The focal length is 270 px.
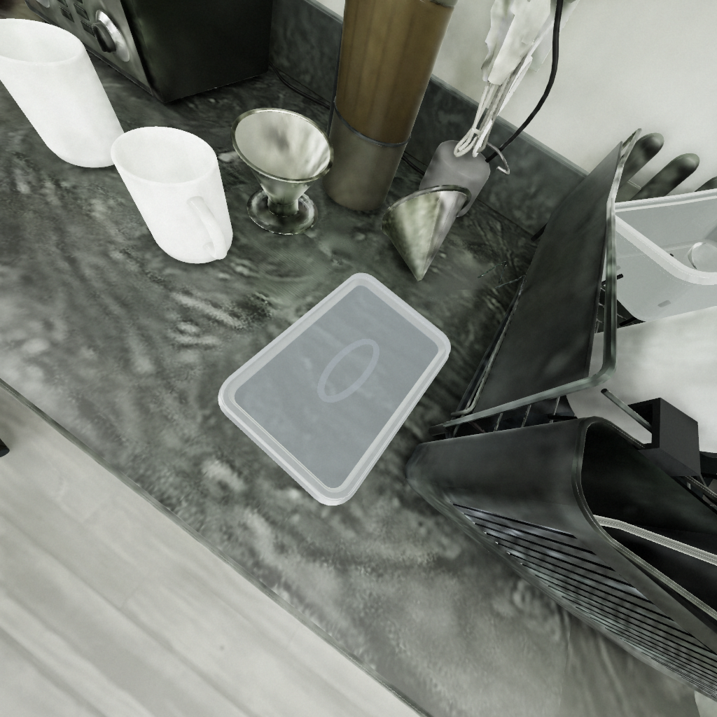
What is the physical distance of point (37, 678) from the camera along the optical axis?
68.9 cm

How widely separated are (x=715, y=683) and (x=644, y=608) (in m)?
0.076

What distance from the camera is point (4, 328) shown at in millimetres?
225

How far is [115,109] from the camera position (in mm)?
361

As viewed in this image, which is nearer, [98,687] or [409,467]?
[409,467]

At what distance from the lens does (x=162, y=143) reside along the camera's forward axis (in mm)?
247

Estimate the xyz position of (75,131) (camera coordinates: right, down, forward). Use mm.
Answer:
(-291, -233, 279)

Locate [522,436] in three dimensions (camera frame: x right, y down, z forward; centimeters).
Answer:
(8.7, 4.1, 14.3)

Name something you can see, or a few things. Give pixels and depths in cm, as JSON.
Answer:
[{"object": "cone coffee filter", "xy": [430, 213], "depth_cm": 28.8}, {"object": "black dish rack", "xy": [548, 325], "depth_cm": 20.2}, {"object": "steel coffee dripper", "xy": [283, 150], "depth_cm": 31.5}, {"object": "white mug", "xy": [183, 190], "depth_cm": 22.1}, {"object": "plastic lid", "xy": [367, 389], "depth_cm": 27.7}]

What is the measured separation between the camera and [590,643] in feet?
0.760

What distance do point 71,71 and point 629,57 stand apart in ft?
1.905

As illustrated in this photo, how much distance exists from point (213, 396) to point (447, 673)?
0.281 meters

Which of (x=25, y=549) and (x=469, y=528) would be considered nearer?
(x=469, y=528)

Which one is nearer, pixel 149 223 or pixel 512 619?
pixel 512 619

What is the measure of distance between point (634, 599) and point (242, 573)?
227 mm

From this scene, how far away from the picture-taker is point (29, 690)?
2.228 ft

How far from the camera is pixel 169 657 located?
0.757m

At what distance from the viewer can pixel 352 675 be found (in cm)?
82.9
